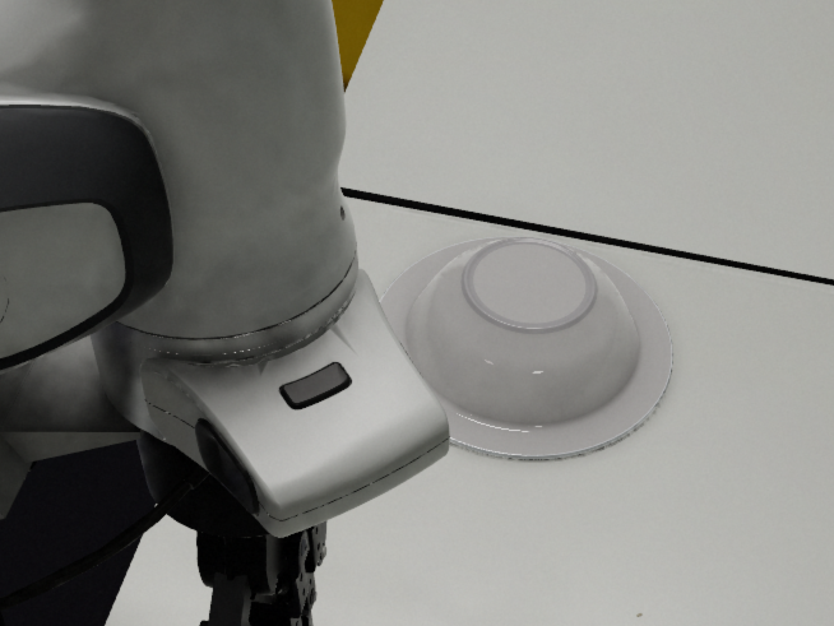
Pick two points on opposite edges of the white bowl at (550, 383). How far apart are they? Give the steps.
True size ~ 13.0 cm
Edges: (484, 238), (593, 450)
Size in the image = sqrt((593 - 484)**2 + (450 - 238)**2) = 238 px
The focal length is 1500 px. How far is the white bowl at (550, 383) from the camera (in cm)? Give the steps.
Distance = focal length * true size / size in the image = 1500 * 13.0 / 238 = 81.9 cm
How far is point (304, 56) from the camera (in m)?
0.404
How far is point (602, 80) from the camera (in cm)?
98.9
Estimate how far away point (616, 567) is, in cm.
74.1
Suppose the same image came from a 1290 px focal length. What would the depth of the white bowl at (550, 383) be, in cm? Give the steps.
Distance = focal length * true size / size in the image = 1290 * 13.0 / 238 = 70.5 cm
